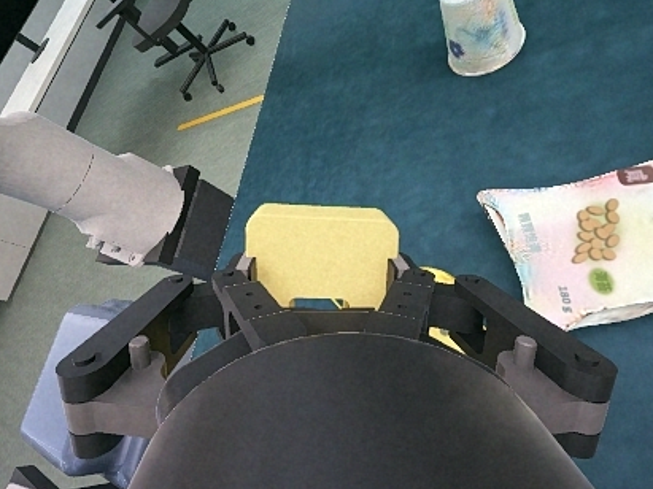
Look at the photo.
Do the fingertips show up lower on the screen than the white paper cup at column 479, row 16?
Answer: Yes.
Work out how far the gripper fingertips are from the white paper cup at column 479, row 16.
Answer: Around 0.288 m.
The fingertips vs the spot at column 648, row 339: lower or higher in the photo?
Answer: Higher.
